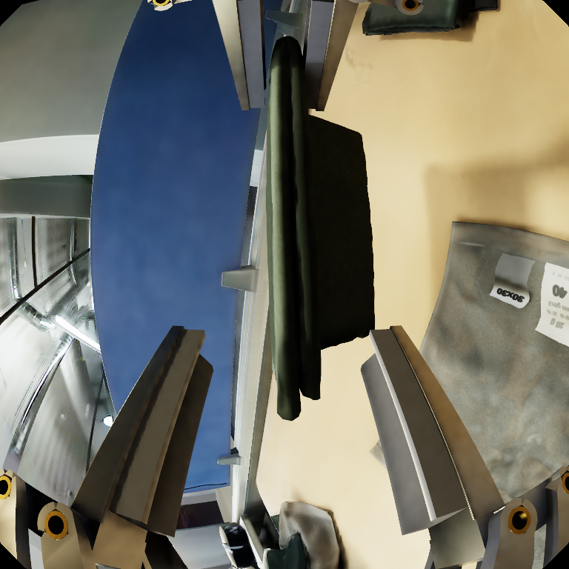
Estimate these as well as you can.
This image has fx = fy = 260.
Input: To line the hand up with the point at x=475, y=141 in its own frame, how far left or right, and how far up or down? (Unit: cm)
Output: Right 17.7 cm, up 9.8 cm.
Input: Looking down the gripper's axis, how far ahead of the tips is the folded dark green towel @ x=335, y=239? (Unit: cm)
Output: 8.9 cm.
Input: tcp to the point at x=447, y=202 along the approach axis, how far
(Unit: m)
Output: 0.156 m.
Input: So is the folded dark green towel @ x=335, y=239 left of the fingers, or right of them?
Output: Right.
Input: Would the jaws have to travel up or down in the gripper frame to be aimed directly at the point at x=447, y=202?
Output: Up.
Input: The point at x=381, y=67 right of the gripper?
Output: Yes.
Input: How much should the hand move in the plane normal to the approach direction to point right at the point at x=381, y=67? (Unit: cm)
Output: Right 13.5 cm, up 20.6 cm.
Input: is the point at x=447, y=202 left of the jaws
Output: No.
